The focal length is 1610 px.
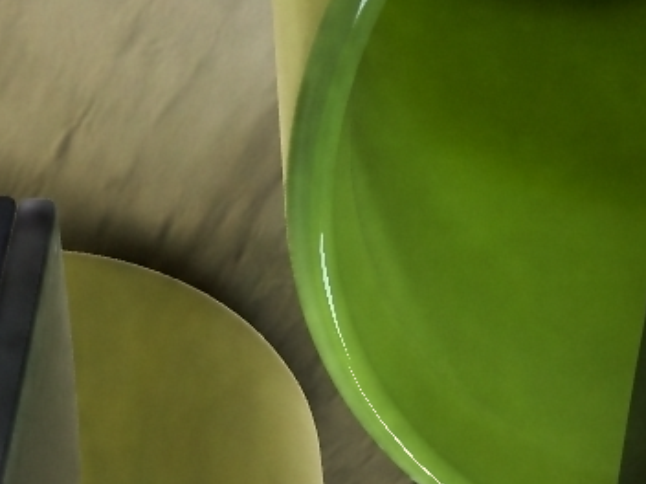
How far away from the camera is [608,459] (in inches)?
5.36

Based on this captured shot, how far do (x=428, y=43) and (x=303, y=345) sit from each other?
0.07m

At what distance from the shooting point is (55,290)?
0.08m

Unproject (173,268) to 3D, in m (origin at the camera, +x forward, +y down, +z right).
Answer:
(0.230, 0.004, -0.021)

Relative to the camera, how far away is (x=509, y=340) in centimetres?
14.2

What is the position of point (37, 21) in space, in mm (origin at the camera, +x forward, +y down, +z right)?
(203, -28, -36)

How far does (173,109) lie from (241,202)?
1.8 cm

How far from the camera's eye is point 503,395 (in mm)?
134

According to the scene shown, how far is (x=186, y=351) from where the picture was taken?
21.4cm

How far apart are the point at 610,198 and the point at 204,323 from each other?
2.77 inches

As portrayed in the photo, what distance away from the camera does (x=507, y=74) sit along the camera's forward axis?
0.611 feet

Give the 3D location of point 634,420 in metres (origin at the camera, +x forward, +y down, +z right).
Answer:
(0.092, 0.010, 0.018)

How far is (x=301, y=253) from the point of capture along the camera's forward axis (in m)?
0.11

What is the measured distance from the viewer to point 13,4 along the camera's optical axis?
0.661ft

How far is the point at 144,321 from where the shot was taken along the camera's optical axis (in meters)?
0.21
